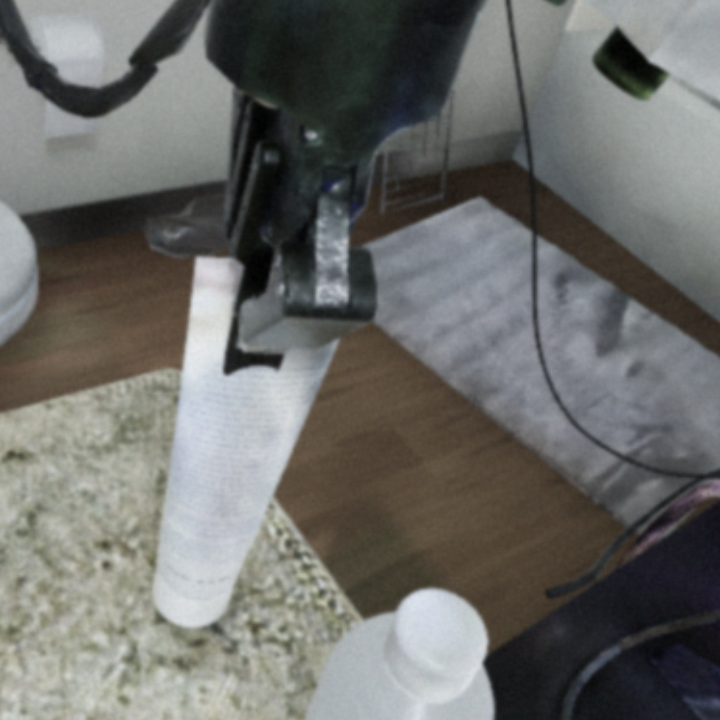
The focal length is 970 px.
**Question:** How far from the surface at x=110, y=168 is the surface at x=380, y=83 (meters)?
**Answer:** Around 1.76m, point to point.

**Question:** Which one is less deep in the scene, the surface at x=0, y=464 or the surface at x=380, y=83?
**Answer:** The surface at x=380, y=83 is in front.

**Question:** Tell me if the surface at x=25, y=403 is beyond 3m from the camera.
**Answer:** No

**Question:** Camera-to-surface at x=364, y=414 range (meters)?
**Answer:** Estimated at 1.83m.

